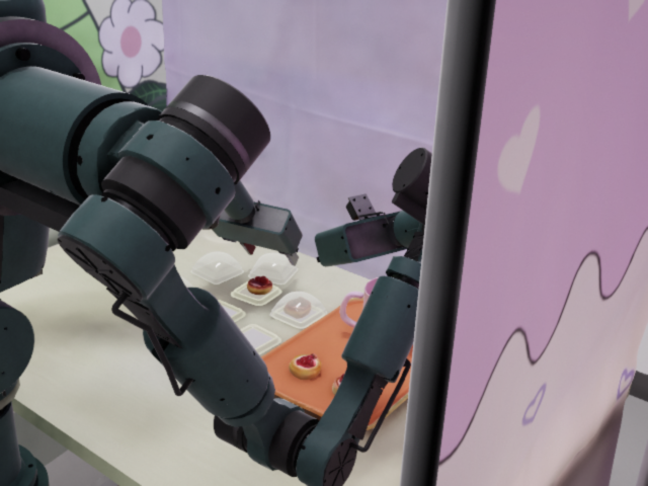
Could you figure out which of the clear lid @ column 225, row 265 and point column 146, row 190 is farther away?
It would be the clear lid @ column 225, row 265.
Please compute the straight-line distance between point column 184, row 399 and the egg tart @ column 266, row 285.
I get 315 millimeters.
How far off is point column 406, row 196 from whoever took this picture?
818 millimeters, roughly.
what is distance of point column 291, row 448 to the camera
Close to 773 millimeters.
Compute the depth of the egg tart @ column 266, row 285 in camera coordinates.
Approximately 1384 millimeters.
Tell me how far it is between point column 406, row 196 and point column 146, row 190.
Looks like 340 millimeters.
